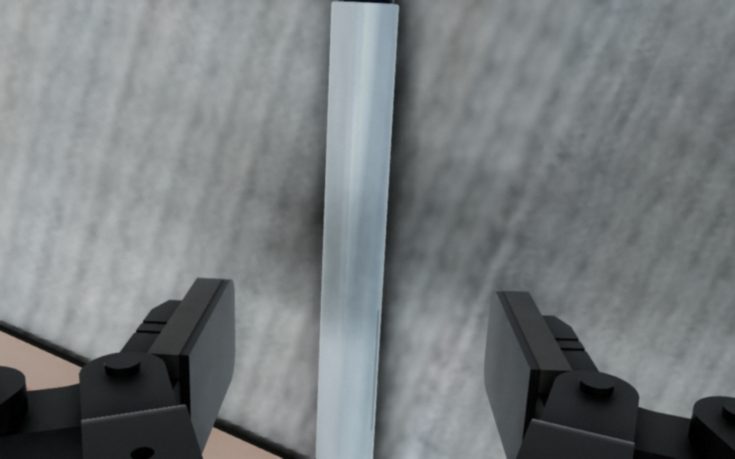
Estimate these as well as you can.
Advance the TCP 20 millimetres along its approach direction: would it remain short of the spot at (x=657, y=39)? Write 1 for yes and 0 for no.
1

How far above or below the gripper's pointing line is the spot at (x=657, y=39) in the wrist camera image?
It's 56 millimetres up.

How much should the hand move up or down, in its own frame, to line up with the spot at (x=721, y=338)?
14 millimetres down in the wrist view.

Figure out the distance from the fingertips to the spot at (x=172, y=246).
About 54 millimetres straight-line.

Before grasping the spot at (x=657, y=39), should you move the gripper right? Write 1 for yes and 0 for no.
1

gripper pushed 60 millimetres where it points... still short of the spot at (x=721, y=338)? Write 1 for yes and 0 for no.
0

